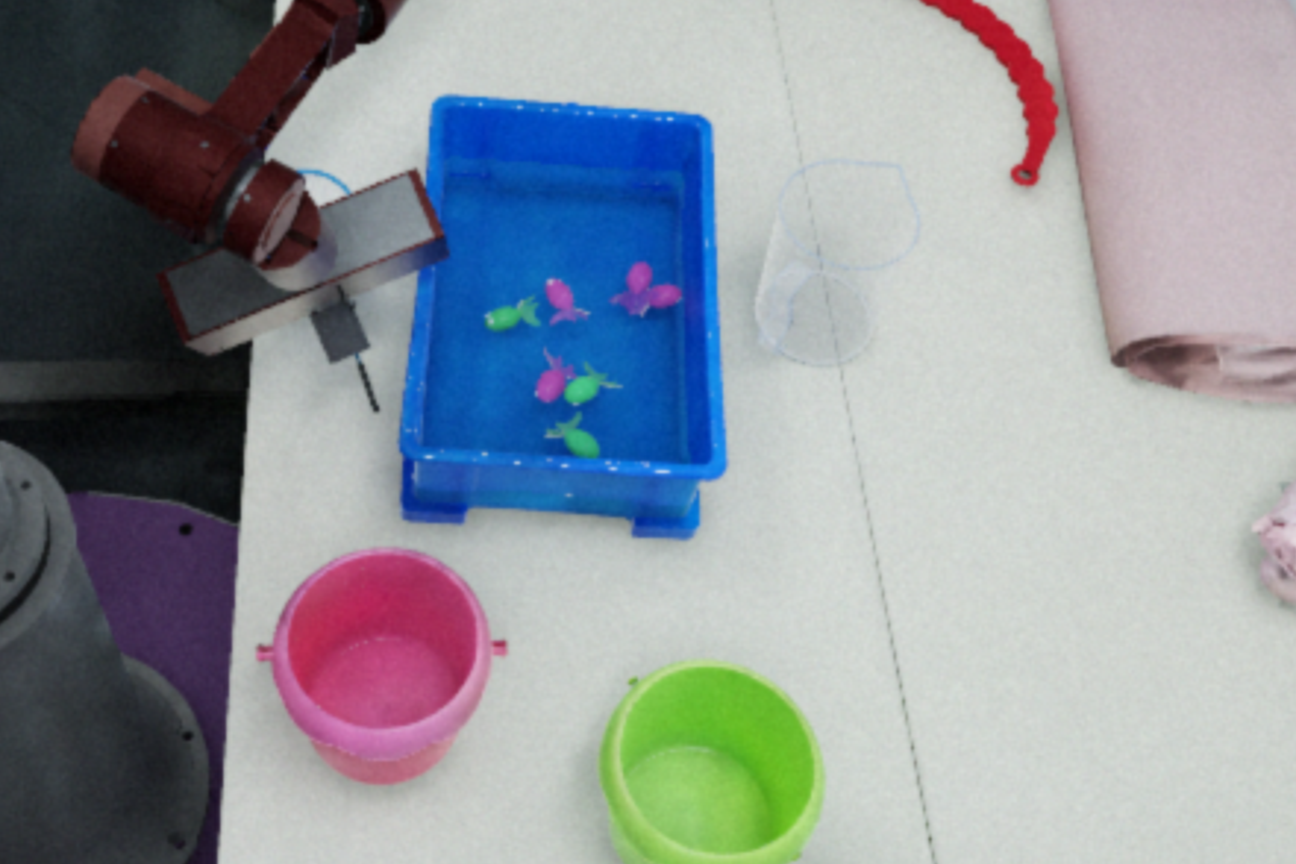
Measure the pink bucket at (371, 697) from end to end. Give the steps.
Real size ≈ 11.8 cm
Edges: (308, 734), (464, 579)
Size in pixels = √((464 − 308)² + (734 − 579)²) = 220 px
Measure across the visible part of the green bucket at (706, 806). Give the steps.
Real size ≈ 11.8 cm
Edges: (599, 775), (825, 775)
Size in pixels = 825 − 599 = 226 px
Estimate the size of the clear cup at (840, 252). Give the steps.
Real size ≈ 14.4 cm
Edges: (814, 366), (861, 162)
Size in pixels = √((861 − 814)² + (366 − 162)²) = 209 px
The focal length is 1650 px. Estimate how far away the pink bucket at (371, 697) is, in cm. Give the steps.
Distance from the camera = focal length × real size ÷ size in pixels = 1650 × 11.8 ÷ 220 = 88.5 cm
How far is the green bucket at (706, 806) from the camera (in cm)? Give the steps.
Distance from the camera = focal length × real size ÷ size in pixels = 1650 × 11.8 ÷ 226 = 86.2 cm
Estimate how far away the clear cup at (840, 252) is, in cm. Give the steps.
Distance from the camera = focal length × real size ÷ size in pixels = 1650 × 14.4 ÷ 209 = 113.7 cm
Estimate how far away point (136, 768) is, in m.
1.222
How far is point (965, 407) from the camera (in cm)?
113.0
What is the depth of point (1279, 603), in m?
1.057
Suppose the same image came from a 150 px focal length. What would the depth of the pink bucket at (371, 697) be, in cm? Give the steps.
Distance from the camera = focal length × real size ÷ size in pixels = 150 × 11.8 ÷ 220 = 8.0 cm
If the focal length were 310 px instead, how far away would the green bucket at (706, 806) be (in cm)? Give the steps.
Distance from the camera = focal length × real size ÷ size in pixels = 310 × 11.8 ÷ 226 = 16.2 cm
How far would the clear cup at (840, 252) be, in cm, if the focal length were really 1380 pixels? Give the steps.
Distance from the camera = focal length × real size ÷ size in pixels = 1380 × 14.4 ÷ 209 = 95.1 cm
